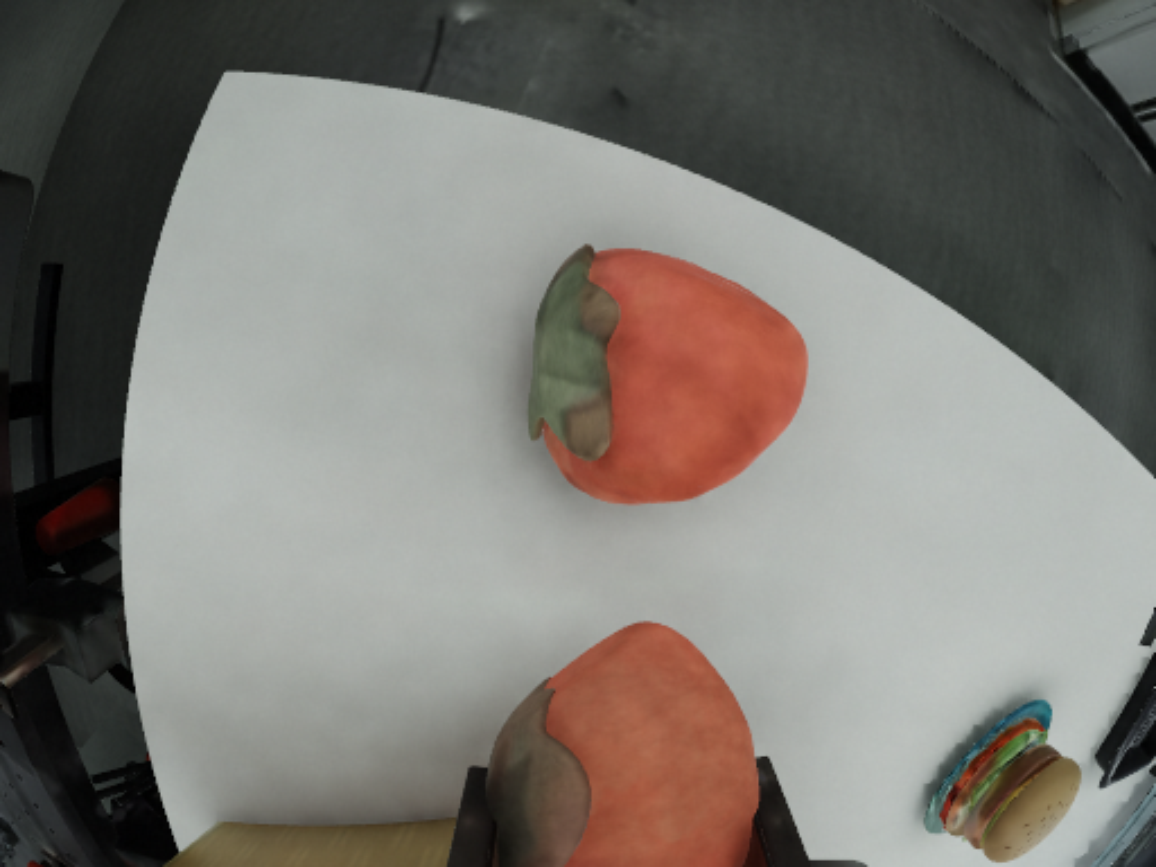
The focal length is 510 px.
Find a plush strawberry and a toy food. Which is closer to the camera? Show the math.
Plush strawberry: pixel (725, 366), depth ≈ 7.6 cm
Toy food: pixel (978, 827), depth ≈ 14.3 cm
Depths: 7.6 < 14.3
Answer: plush strawberry
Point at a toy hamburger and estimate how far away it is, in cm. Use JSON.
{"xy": [1010, 813], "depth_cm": 13.1}
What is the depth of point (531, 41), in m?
0.778
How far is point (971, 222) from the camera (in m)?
0.898
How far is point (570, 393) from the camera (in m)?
0.091
